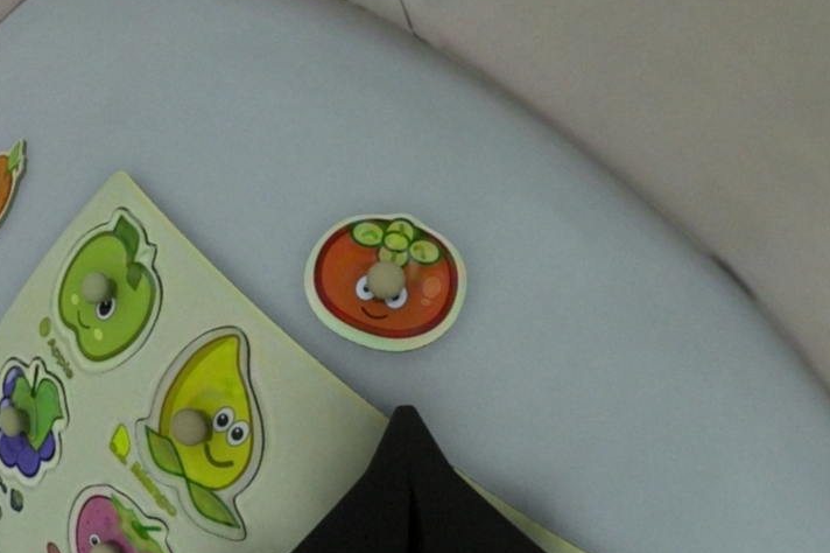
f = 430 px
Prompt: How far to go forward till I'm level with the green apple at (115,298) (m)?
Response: The forward offset of the green apple at (115,298) from the gripper's fingertips along the tool axis is 0.04 metres.

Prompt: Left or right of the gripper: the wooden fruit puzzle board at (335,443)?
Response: In the photo, the wooden fruit puzzle board at (335,443) is found to the left of the gripper.

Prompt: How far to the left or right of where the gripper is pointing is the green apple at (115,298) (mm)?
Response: To be in line with the green apple at (115,298), the fingertips should slide 106 millimetres left.

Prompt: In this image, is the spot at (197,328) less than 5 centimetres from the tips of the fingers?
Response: no

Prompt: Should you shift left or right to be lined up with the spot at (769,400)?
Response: With respect to the fingers, the spot at (769,400) is located on the right.

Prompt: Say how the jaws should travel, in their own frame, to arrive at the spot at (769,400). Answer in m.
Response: Measured from the fingertips in the gripper's own frame, the spot at (769,400) lies 0.15 metres right, 0.02 metres down and 0.01 metres forward.

